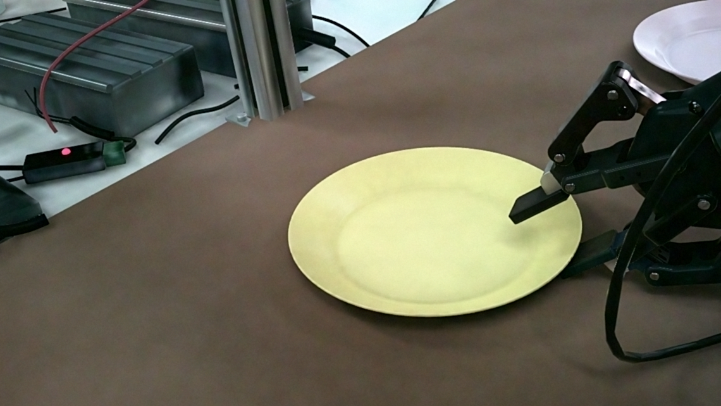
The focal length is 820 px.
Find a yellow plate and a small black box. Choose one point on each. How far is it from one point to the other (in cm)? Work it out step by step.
Yellow plate: pixel (462, 260), depth ≈ 51.7 cm
Small black box: pixel (100, 155), depth ≈ 68.7 cm
Gap across the image ≈ 28.3 cm
Depth gap = 68.7 - 51.7 = 17.0 cm
Straight-line distance = sqrt(gap across the image^2 + depth gap^2) = sqrt(28.3^2 + 17.0^2) = 33.0 cm
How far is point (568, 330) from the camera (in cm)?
46.1
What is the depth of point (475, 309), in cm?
45.3
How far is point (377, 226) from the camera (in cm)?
55.8
